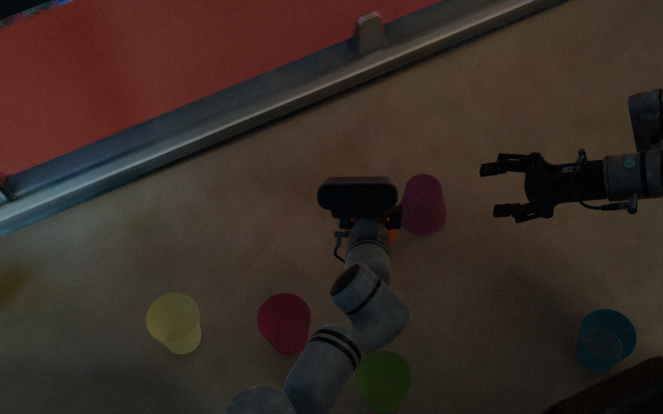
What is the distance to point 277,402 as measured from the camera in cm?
87.1

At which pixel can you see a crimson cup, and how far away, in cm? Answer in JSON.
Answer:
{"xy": [287, 333], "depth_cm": 135.3}

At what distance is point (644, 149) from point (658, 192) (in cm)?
9.8

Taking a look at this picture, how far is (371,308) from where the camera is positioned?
1009 mm

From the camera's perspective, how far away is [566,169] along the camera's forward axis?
111.5 cm

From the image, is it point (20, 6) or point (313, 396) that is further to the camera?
point (20, 6)

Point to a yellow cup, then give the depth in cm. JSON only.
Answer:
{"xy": [177, 319], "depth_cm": 136.5}

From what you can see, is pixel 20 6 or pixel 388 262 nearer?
pixel 388 262

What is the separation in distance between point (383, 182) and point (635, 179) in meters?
0.296

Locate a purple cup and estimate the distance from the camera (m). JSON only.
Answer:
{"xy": [428, 203], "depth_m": 1.357}

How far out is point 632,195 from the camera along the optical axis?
1.065 m

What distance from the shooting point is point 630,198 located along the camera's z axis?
1.062 metres

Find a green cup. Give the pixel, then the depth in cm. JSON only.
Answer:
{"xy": [382, 372], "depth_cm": 130.2}

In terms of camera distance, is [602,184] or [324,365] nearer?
[324,365]

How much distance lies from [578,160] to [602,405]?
41.0 centimetres

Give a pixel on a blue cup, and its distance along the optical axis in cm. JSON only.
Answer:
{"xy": [609, 325], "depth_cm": 128.9}

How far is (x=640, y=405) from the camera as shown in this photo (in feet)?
2.395

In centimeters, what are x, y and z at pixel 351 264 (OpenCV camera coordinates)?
(2.4, 6.8, 107.4)

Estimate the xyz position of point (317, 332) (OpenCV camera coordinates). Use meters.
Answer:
(-0.015, 0.135, 0.982)

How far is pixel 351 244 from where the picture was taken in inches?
44.94

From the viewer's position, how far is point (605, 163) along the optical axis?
1087mm
